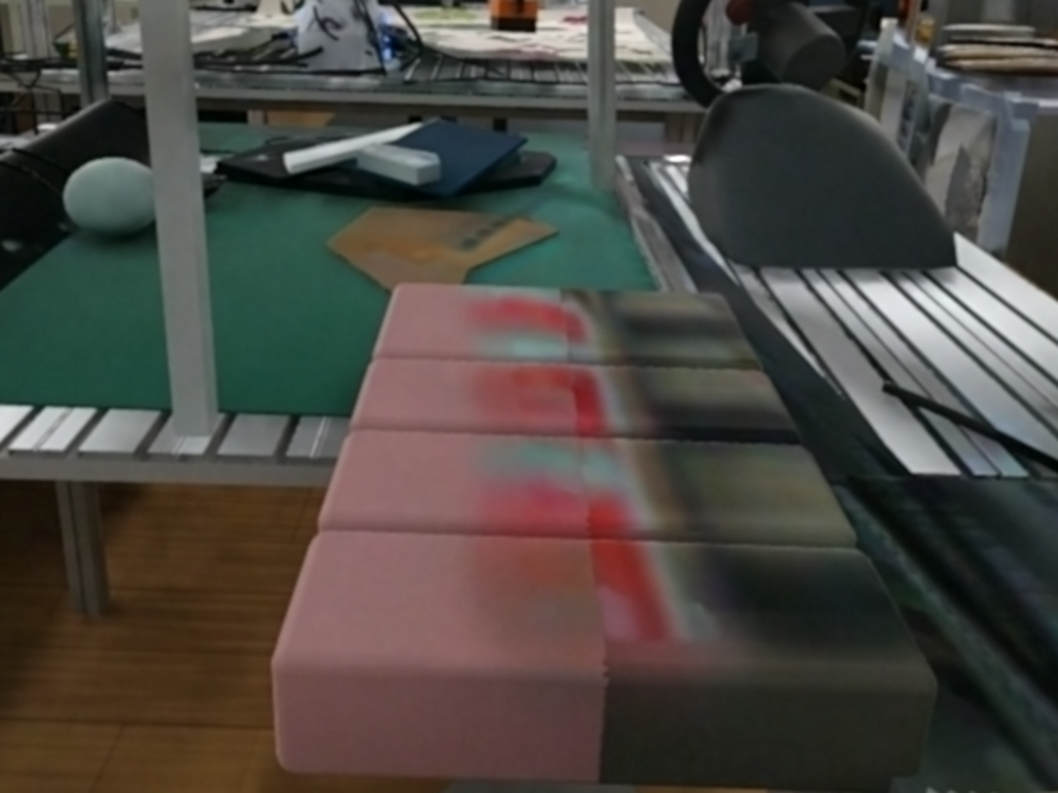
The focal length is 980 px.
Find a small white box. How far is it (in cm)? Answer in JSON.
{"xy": [399, 169], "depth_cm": 103.3}
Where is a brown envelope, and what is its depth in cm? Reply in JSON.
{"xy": [421, 238], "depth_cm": 93.7}
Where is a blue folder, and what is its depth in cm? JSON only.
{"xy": [466, 157], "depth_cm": 111.4}
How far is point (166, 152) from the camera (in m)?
0.53
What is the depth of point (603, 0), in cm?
108.2
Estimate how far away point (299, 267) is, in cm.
86.1
